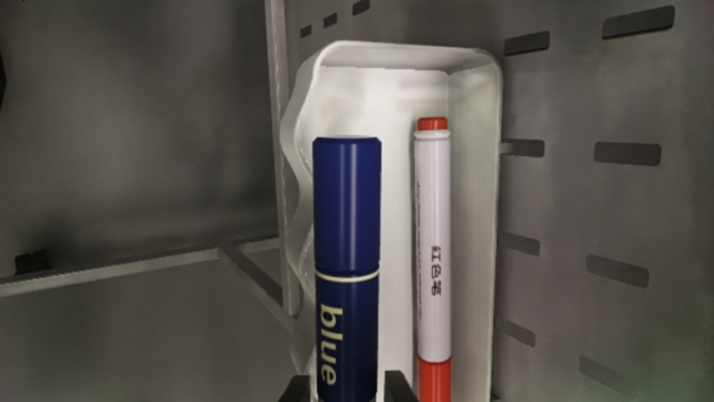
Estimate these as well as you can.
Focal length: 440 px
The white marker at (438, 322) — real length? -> 11.0 centimeters
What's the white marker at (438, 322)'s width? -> 1.5 centimeters
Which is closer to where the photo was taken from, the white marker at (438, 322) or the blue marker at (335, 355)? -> The blue marker
